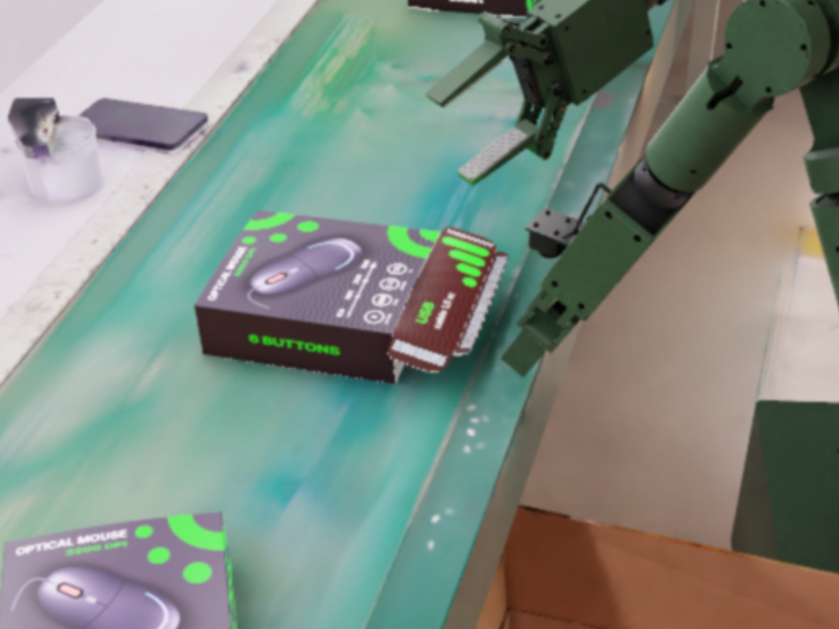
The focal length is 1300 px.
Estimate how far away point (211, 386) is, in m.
1.143
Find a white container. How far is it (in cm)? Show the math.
Location: (77, 177)
Endpoints: (26, 171), (97, 148)
Span in pixels = √((97 − 26)² + (171 − 148)²) = 75 px
Actual span ≈ 7.9 cm
Distance from the camera = focal length × actual span / span in pixels = 1300 × 7.9 / 75 = 136.9 cm
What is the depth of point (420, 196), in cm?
135.0
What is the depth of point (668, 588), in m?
1.256
